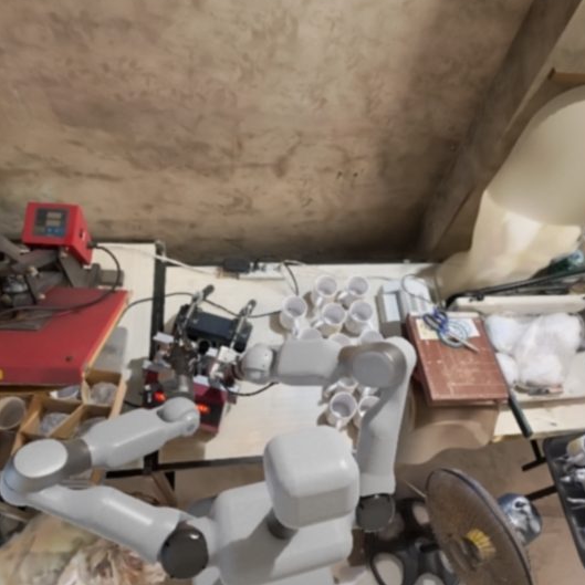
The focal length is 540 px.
- Depth to the white mug at [341, 415], please.
A. 3.24 meters
B. 1.74 meters
- B. 1.74 meters
- The large red heat press at [60, 333] and the electric fan at [487, 539]: distance?
A. 2.02 meters
B. 1.15 meters
- B. 1.15 meters
- Could you check if the large red heat press at [60, 333] is closer to the camera than 2 meters?
A. Yes
B. No
- A. Yes
- between the electric fan at [487, 539] and the surface at [583, 522] which is further from camera
A. the electric fan at [487, 539]
B. the surface at [583, 522]
- B. the surface at [583, 522]
- Is the surface at [131, 206] more remote from the camera than the surface at [344, 366]?
A. No
B. Yes
- B. Yes
- From the camera's point of view, is the surface at [225, 101] more than 1 meter away?
A. Yes
B. No
- A. Yes
